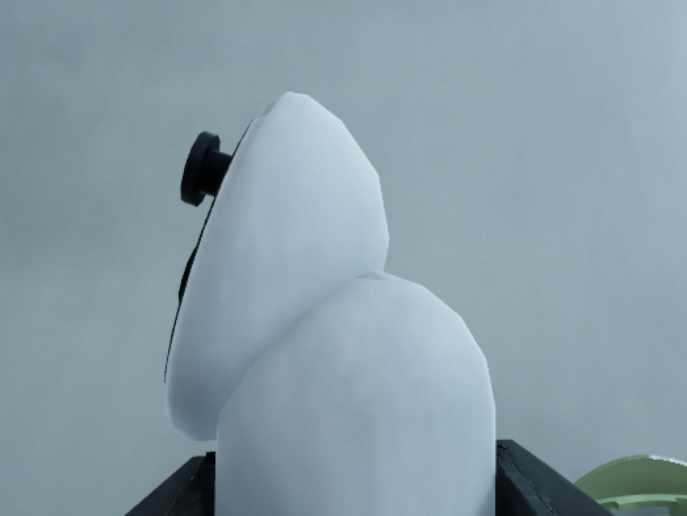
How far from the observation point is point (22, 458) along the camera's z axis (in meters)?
0.196

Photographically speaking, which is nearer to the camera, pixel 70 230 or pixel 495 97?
pixel 70 230

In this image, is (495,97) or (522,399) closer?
(522,399)

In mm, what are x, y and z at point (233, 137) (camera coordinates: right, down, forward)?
(-45, -50, 245)

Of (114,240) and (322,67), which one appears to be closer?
(114,240)

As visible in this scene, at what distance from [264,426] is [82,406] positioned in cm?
15.7

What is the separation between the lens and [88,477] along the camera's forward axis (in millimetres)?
194

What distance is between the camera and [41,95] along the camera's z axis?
0.822 feet

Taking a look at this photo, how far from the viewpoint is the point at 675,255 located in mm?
229

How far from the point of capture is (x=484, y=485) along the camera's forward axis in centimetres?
7.4

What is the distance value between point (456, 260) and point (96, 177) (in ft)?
0.474

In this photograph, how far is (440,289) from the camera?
22.2cm

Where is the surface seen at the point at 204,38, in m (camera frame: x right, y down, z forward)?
(-0.061, -0.097, 0.264)

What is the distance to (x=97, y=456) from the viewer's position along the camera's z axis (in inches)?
7.73

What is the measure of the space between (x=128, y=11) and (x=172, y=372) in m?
0.242

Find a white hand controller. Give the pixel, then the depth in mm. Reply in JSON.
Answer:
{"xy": [325, 460], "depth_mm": 67}

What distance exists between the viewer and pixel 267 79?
257 millimetres

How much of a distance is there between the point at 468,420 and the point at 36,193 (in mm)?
214
